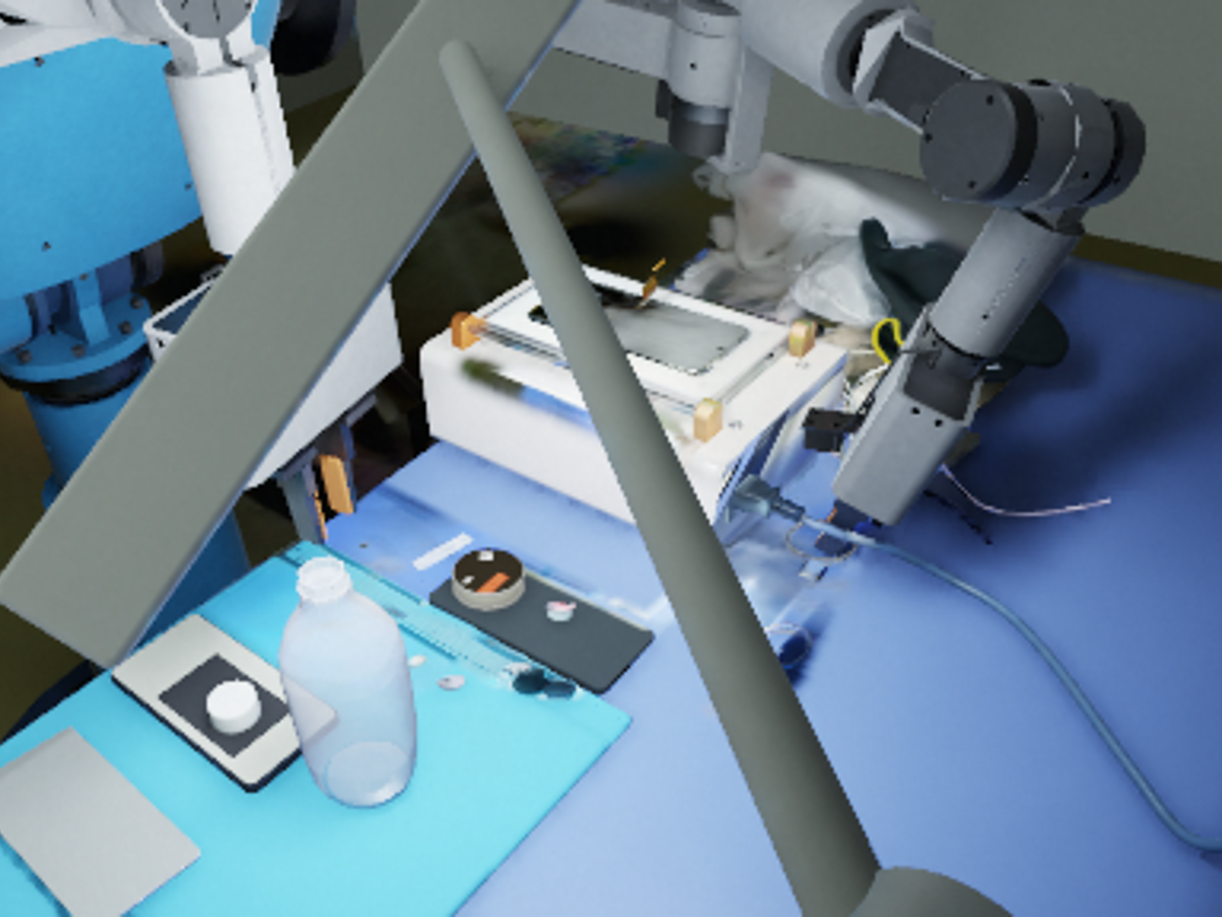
> Can you estimate how wide the clear plastic bottle at (348, 756) actually is? Give it in centimetres. Answer in JSON.
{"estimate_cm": 6.7}
> Measure how far the clear plastic bottle at (348, 756) and the power cord at (746, 498) are from each other. Give it in centimetres. Answer in JSON.
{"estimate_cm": 32.0}
